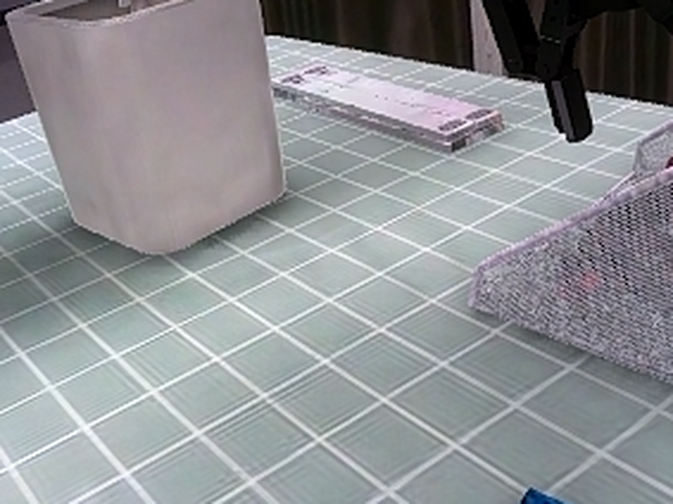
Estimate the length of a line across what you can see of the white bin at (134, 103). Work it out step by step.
Actual span ≈ 16.7 cm
Opposite edges: (26, 78), (263, 31)
Span in the image = √((263 − 26)² + (78 − 31)²) = 242 px
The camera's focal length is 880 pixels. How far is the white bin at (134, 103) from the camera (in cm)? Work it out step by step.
Distance = focal length × actual span ÷ span in the image = 880 × 16.7 ÷ 242 = 60.7 cm
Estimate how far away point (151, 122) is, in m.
0.561
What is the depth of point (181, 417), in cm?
43.7
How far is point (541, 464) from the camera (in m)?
0.370
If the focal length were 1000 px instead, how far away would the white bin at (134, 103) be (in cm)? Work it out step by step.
Distance = focal length × actual span ÷ span in the image = 1000 × 16.7 ÷ 242 = 69.0 cm
